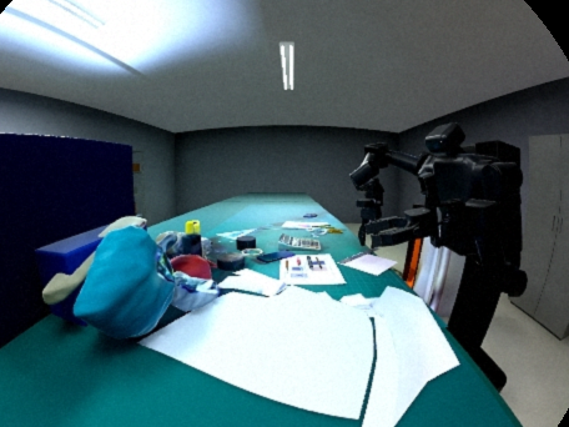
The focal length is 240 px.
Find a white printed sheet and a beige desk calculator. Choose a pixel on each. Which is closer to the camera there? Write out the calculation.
White printed sheet: pixel (295, 279), depth ≈ 76.6 cm
Beige desk calculator: pixel (315, 245), depth ≈ 110.1 cm
Depths: 76.6 < 110.1
Answer: white printed sheet
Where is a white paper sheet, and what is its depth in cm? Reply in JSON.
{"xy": [364, 261], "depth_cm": 90.9}
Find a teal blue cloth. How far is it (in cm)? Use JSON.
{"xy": [119, 287], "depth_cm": 37.5}
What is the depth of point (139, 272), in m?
0.42
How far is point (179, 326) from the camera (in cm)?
49.2
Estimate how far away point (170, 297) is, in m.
0.50
